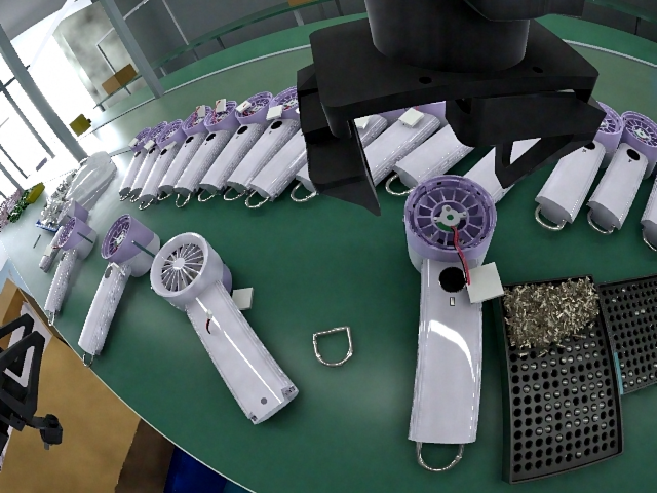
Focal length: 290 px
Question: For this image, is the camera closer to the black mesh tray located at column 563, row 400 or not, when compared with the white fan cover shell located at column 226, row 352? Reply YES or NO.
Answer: YES

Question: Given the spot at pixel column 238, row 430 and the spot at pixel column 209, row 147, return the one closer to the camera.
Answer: The spot at pixel column 238, row 430, I think.

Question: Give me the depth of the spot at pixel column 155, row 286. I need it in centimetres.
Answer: Somewhere near 21.9 cm.

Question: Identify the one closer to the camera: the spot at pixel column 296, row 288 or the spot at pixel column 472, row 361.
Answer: The spot at pixel column 472, row 361 sits closer.

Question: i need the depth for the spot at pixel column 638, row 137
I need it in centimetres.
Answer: It's about 17.5 cm away.

